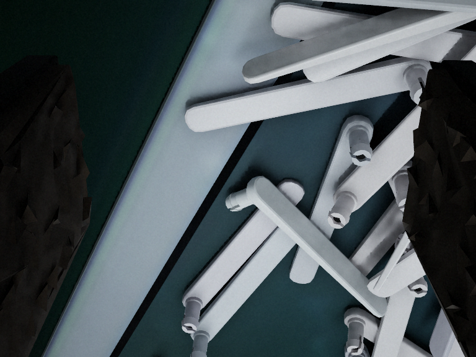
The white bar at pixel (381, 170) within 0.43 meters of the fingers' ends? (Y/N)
Y

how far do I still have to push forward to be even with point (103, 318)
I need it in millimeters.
189 millimeters

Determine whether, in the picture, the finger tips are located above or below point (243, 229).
Above

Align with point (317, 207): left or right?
Right

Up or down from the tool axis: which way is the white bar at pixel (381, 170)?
Down

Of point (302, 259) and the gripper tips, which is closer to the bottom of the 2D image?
Point (302, 259)

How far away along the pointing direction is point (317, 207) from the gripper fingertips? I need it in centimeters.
16.2 centimeters

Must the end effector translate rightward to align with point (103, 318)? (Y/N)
N

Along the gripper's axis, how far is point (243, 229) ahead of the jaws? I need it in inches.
6.6 inches

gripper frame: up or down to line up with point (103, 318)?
Down

